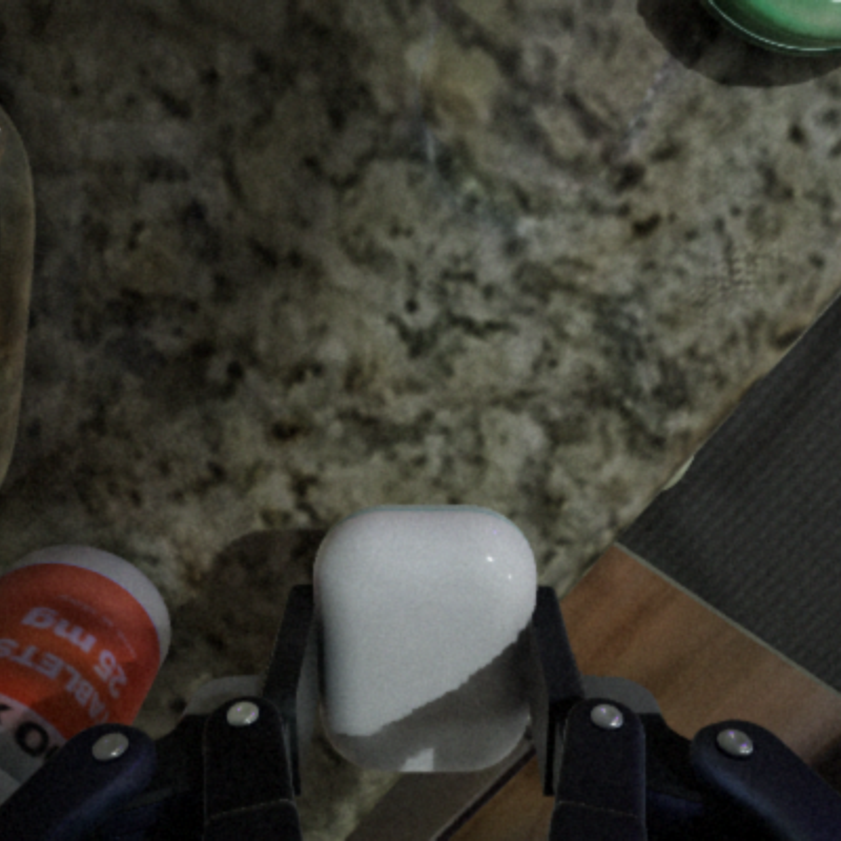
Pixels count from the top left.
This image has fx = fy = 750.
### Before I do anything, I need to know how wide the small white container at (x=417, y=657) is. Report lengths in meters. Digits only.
0.042

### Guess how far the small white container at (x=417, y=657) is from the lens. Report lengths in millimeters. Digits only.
145

